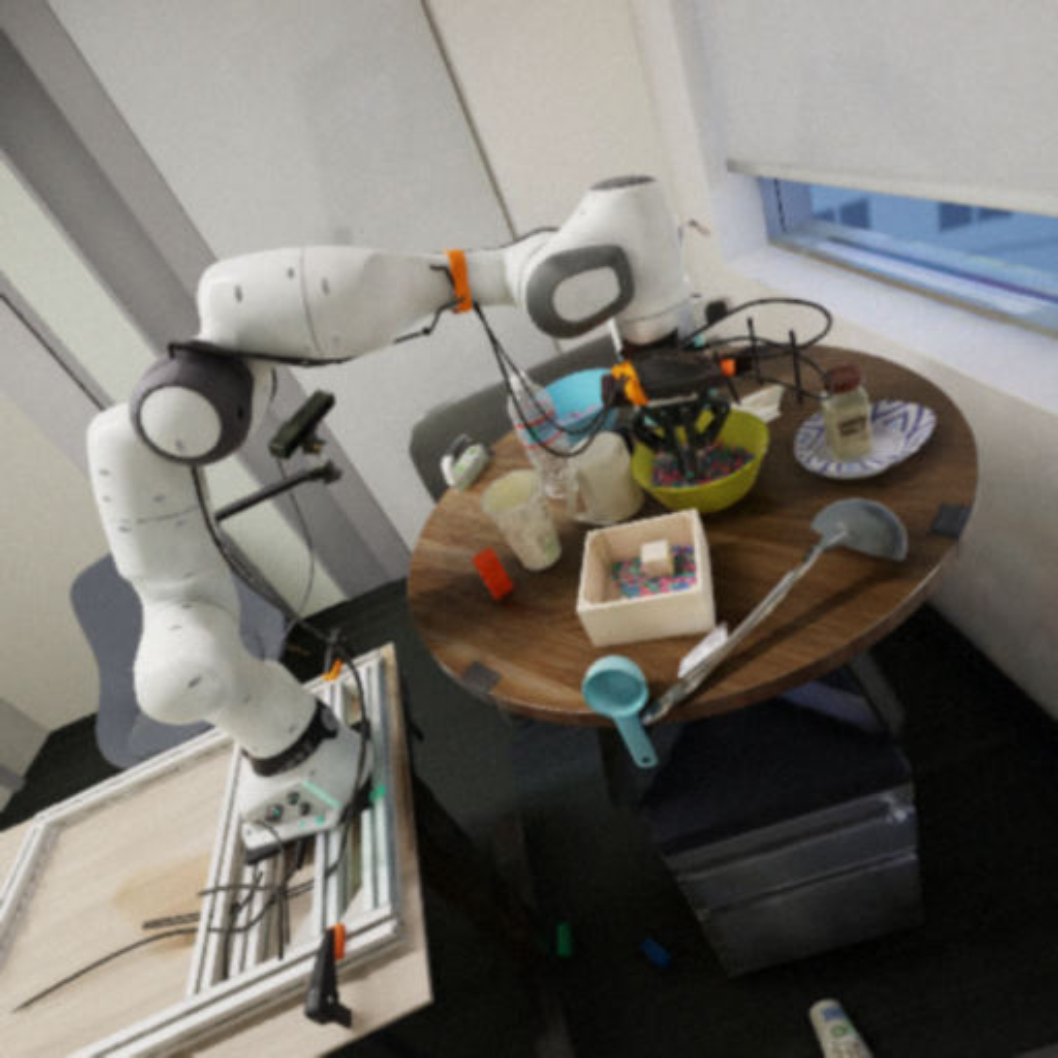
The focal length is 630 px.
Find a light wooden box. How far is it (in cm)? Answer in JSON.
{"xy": [664, 616], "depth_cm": 64.8}
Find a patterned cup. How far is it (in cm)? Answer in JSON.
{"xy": [513, 503], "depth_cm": 85.3}
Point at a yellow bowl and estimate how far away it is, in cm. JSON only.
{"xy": [707, 499], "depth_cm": 75.8}
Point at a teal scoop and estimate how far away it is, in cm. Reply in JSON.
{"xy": [610, 693], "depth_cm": 63.2}
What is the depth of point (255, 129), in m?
1.921
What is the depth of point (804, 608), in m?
0.629
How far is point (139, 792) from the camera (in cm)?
119.4
